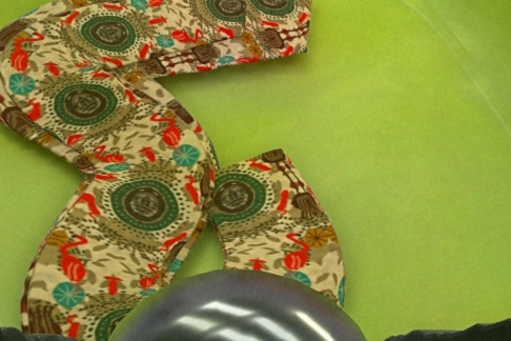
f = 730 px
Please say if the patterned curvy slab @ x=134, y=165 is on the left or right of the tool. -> Left.
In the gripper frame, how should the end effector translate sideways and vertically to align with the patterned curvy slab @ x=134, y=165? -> 41mm to the left, 80mm down.
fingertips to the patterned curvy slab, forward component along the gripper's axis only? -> About 191mm.
